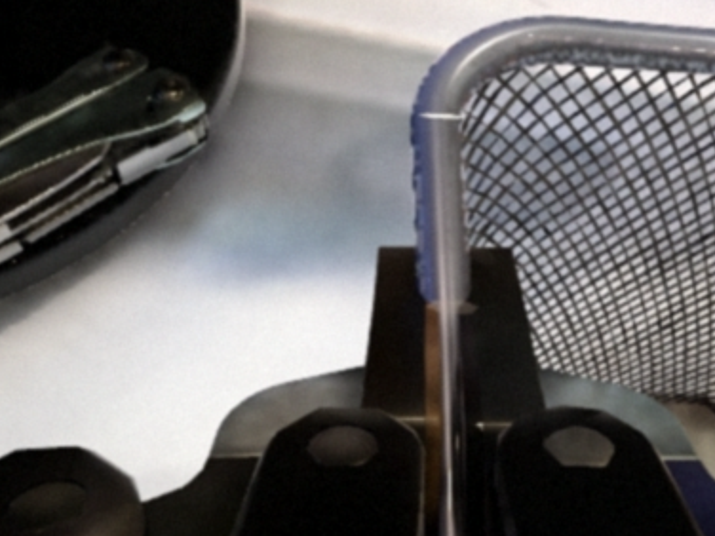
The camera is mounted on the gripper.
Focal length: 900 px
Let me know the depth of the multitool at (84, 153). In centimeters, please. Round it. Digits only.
20
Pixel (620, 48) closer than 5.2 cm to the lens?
no
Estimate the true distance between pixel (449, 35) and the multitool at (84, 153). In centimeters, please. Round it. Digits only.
12
